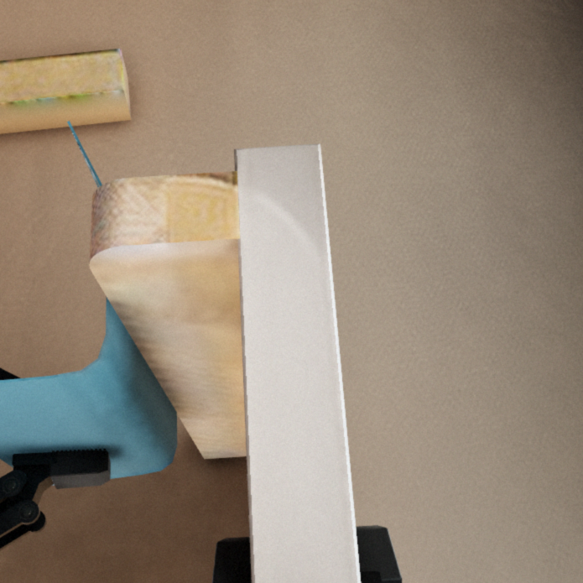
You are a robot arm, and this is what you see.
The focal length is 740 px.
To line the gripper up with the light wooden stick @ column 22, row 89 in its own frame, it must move 6.5 cm up.
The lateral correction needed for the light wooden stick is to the left.
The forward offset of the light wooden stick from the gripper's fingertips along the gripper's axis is 33.3 cm.
